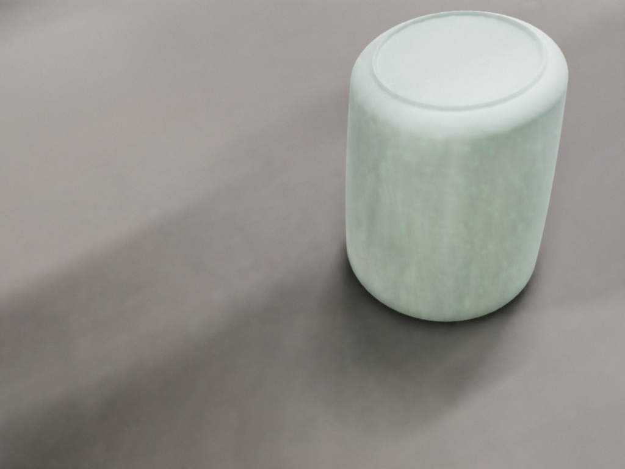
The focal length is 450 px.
z offset the spot at (549, 231) from the spot at (196, 436): 0.026 m
nearer the camera, the green cup @ (469, 167) or the spot at (59, 82): the green cup @ (469, 167)
the spot at (303, 327) range from camera: 0.172 m
camera range to the spot at (245, 193): 0.221 m
closer: the spot at (293, 97) or the spot at (424, 386): the spot at (424, 386)
